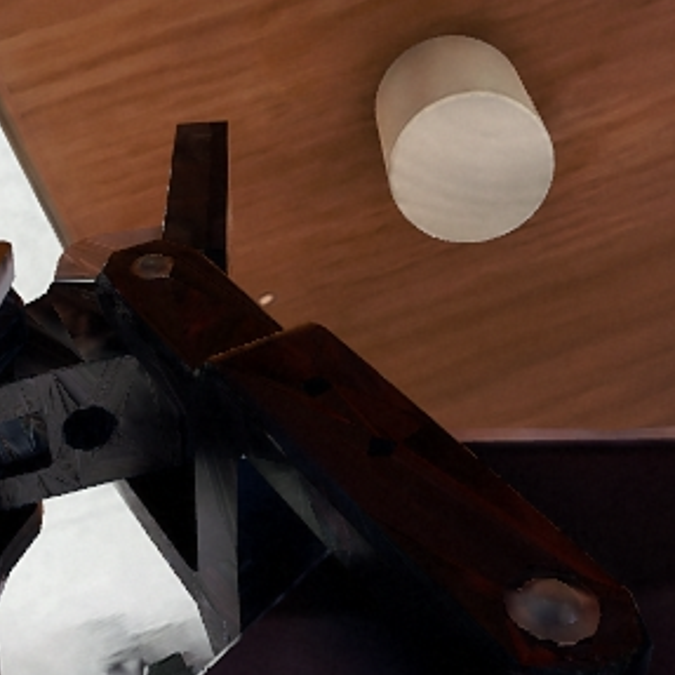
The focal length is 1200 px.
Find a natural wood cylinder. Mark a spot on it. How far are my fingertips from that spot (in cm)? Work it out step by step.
Where the fingertips would meet: at (464, 159), depth ≈ 17.1 cm
Natural wood cylinder: at (499, 158), depth ≈ 20.4 cm
Forward = object depth − fingertip depth = 20.4 − 17.1 = 3.3 cm
Right of the fingertips ≈ 1.2 cm
Down from the fingertips ≈ 0.0 cm
Straight-line distance = √(forward² + right² + down²) = √(3.3² + 1.2² + 0.0²) = 3.5 cm
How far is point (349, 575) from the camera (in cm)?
8.5
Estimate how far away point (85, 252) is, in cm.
13.3
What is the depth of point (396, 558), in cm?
7.8
